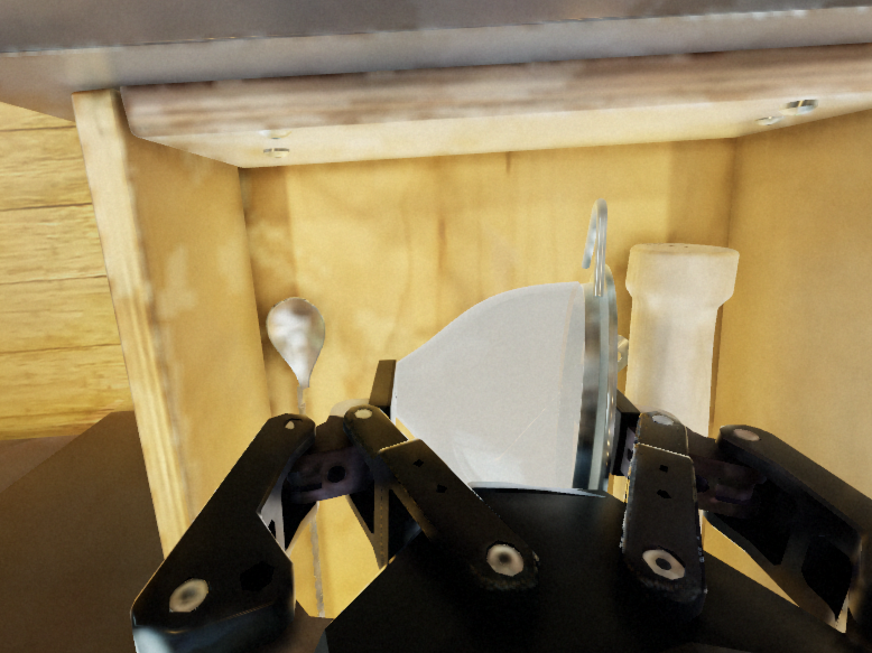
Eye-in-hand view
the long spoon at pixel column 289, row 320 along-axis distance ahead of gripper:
3.7cm
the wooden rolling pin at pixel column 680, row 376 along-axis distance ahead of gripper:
1.9cm
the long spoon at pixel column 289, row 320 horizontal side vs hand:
left
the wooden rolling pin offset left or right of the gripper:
9.3cm to the right
